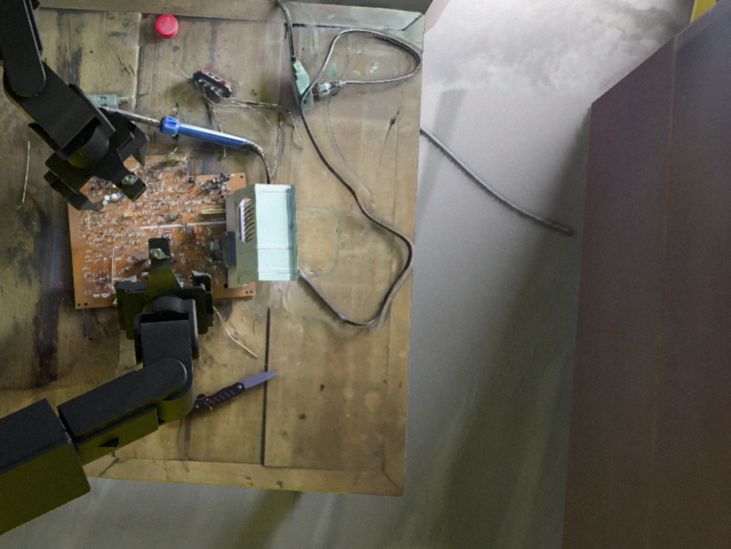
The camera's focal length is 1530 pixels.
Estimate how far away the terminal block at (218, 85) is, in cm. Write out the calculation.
Physical span ≈ 5.7 cm
Endpoints: (195, 72), (232, 93)
Apparent span = √((232 − 195)² + (93 − 72)²) = 43 px
Distance = focal length × physical span ÷ apparent span = 1530 × 5.7 ÷ 43 = 202.8 cm
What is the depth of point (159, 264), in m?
1.860
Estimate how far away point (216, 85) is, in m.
2.065
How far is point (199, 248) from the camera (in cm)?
204.8
